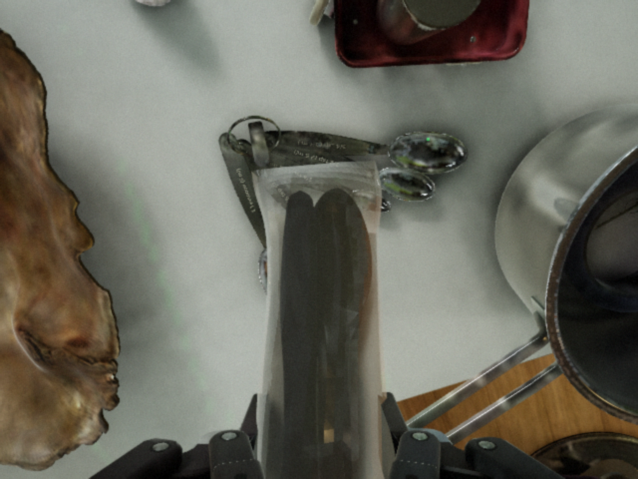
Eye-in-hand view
Would you say the clear plastic wrapped package at pixel (304,405) or the silver pot at pixel (531,252) is farther from the camera?
the silver pot

farther from camera: pixel (481,354) or pixel (79,158)?
pixel (481,354)

Using depth, how far is the silver measuring spoons at pixel (447,150) from pixel (481,354)? [metres]
0.161 m

What is the depth value of the silver measuring spoons at pixel (447,150)? [metres]
0.291 m

